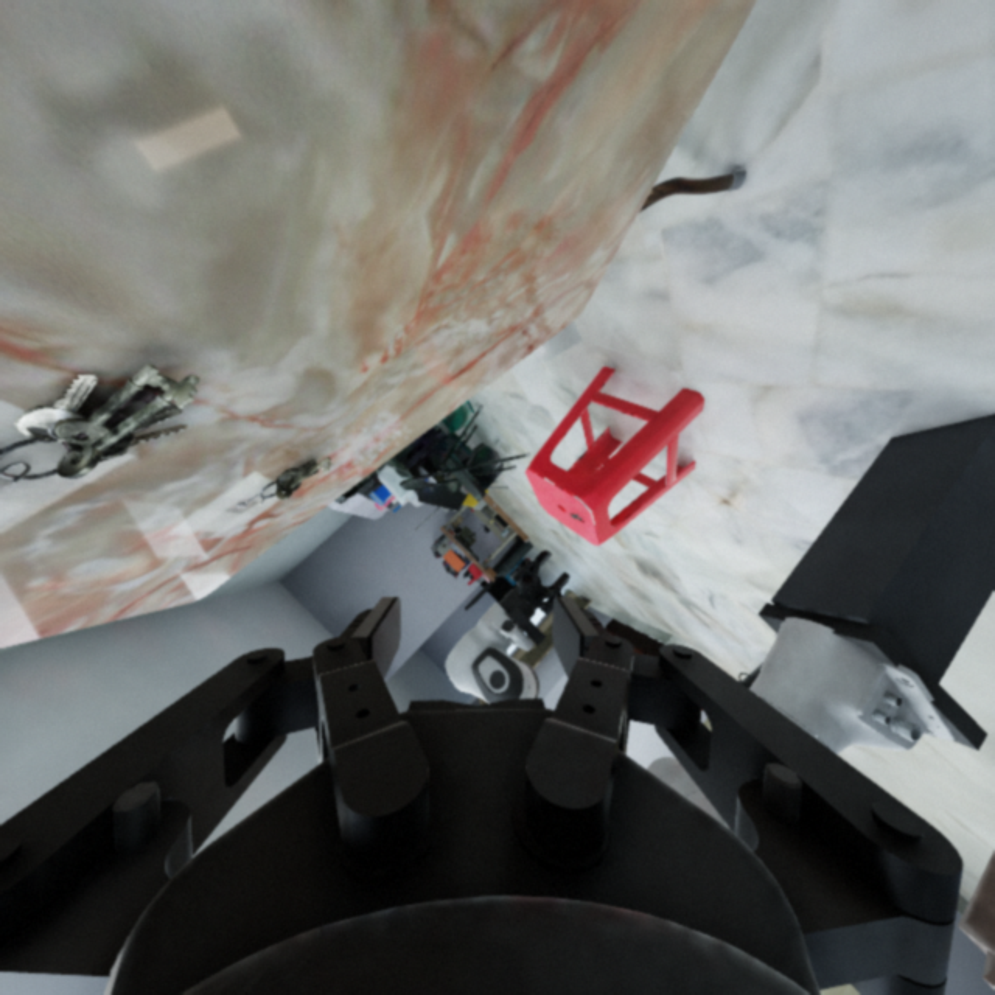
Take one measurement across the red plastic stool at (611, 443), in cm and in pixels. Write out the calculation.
Real size ≈ 42.1 cm
Edges: (569, 411), (669, 488)
Size in pixels = √((669 − 569)² + (488 − 411)²) = 126 px
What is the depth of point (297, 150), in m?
0.17
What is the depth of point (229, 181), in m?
0.16
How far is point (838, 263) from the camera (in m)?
0.56
